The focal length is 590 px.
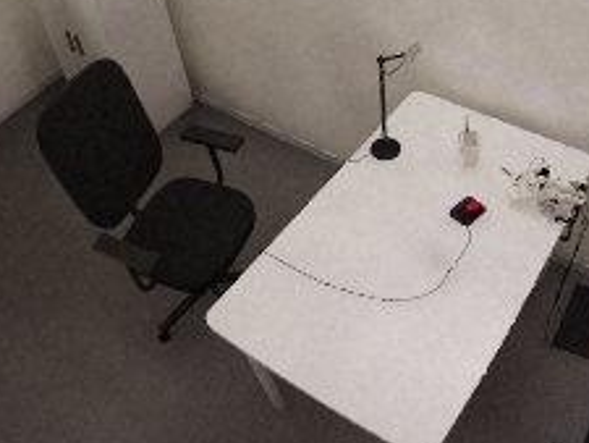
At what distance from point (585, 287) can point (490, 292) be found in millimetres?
993

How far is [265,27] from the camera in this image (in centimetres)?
260.1

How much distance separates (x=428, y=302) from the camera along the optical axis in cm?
161.0

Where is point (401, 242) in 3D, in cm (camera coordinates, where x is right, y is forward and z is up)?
(32.3, 175.4, -6.6)

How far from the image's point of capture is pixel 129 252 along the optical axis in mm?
1915

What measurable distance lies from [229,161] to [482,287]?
6.020ft

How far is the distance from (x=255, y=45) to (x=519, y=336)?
180.2 centimetres

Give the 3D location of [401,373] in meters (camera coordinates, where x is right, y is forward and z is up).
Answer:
(0.271, 1.491, -0.403)

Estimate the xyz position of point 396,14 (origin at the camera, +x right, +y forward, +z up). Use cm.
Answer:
(37.1, 204.1, 76.1)

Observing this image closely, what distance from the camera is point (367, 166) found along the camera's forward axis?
1973 millimetres

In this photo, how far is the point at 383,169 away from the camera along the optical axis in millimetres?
1954

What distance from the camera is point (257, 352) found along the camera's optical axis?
1.597m

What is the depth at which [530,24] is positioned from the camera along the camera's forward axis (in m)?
1.697

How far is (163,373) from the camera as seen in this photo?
7.845ft

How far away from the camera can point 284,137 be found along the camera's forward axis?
123.95 inches

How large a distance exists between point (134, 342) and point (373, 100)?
4.879 ft
